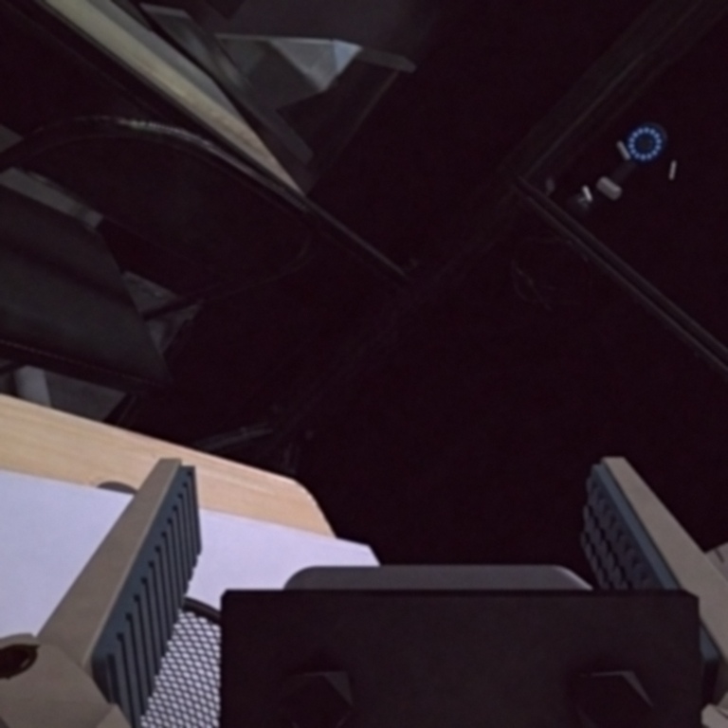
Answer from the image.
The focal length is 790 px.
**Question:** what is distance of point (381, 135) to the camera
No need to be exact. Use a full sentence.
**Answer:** The z-distance from the camera to point (381, 135) is 1.50 m.

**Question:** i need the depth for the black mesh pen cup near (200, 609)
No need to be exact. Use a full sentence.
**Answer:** In camera coordinates, the black mesh pen cup near (200, 609) has a depth of 0.30 m.

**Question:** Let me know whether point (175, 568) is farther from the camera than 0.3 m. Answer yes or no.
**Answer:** No.

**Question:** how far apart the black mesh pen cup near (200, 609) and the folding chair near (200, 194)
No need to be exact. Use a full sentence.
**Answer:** distance from the black mesh pen cup near (200, 609) to the folding chair near (200, 194) is roughly 0.75 m

